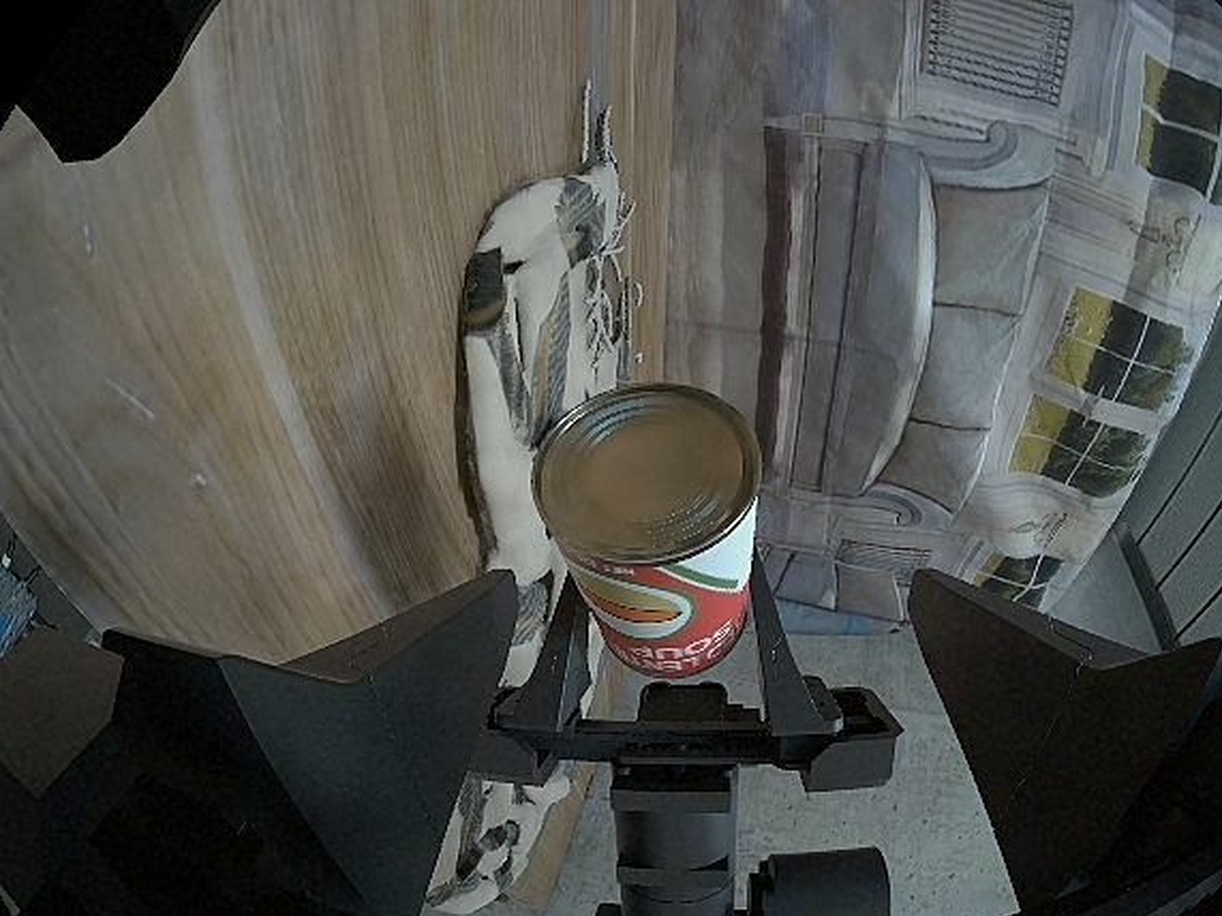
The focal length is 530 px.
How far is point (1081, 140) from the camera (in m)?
0.400
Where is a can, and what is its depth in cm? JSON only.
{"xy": [651, 484], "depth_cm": 14.9}
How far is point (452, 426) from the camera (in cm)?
29.7
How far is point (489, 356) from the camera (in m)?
0.281
